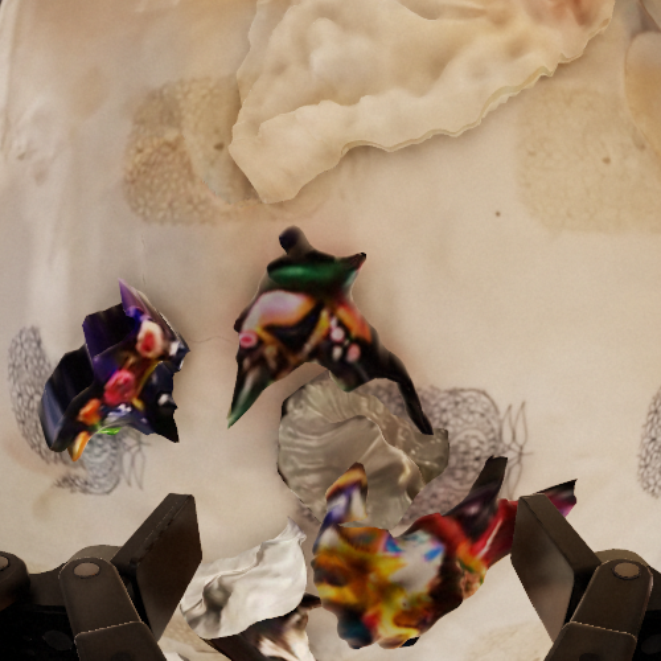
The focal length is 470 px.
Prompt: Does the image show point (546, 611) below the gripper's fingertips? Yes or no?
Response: Yes.

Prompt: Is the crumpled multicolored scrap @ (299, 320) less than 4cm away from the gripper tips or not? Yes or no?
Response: No.

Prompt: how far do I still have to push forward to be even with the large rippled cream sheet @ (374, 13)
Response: 8.7cm.

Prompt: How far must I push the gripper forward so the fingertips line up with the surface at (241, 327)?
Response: 8.5cm.

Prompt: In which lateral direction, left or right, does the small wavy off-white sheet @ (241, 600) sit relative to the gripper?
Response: Left.

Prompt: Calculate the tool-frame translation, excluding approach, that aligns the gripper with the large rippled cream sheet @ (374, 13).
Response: 0.9cm to the right, then 19.4cm up.

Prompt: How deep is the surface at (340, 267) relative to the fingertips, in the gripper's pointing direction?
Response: 7.9cm.

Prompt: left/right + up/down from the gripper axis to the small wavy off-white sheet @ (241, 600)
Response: 5.8cm to the left, then 9.7cm down.

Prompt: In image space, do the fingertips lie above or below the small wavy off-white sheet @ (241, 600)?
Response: Above.

